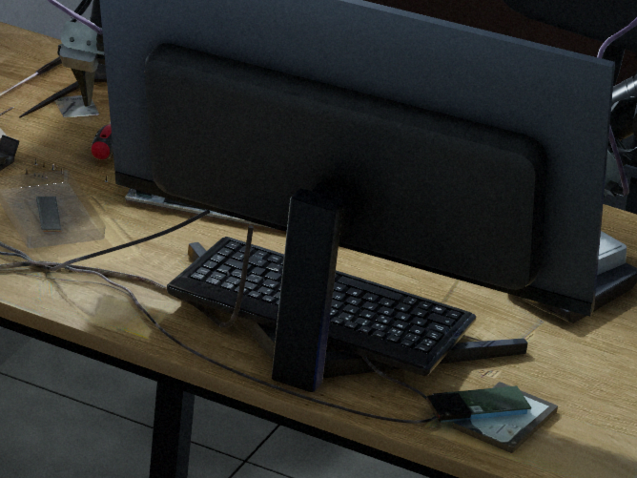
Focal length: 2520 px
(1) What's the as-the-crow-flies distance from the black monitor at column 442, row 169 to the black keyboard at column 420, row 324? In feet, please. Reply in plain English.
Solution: About 0.8 feet.
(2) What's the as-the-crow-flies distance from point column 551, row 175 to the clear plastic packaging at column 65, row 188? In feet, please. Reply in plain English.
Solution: About 2.2 feet.
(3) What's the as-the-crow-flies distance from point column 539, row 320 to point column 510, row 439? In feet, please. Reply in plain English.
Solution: About 0.8 feet.
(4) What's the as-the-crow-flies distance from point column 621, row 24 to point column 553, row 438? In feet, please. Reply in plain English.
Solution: About 4.6 feet.
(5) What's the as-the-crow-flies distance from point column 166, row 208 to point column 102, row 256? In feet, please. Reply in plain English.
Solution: About 0.4 feet.
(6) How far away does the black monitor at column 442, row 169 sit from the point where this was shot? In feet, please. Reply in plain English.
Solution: That's 8.2 feet.
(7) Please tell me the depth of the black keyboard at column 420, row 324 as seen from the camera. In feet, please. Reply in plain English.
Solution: Its depth is about 8.8 feet.
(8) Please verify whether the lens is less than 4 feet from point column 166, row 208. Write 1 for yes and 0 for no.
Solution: 0
